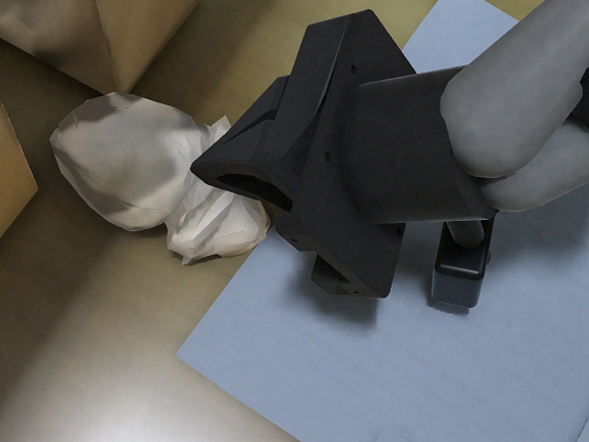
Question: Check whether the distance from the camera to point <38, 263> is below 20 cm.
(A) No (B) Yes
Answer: A

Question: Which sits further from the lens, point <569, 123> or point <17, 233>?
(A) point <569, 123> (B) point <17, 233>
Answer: B

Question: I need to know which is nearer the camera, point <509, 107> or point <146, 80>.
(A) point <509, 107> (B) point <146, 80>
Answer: A

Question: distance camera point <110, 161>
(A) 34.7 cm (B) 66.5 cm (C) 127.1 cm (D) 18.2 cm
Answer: A

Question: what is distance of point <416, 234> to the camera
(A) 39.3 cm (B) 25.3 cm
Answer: A

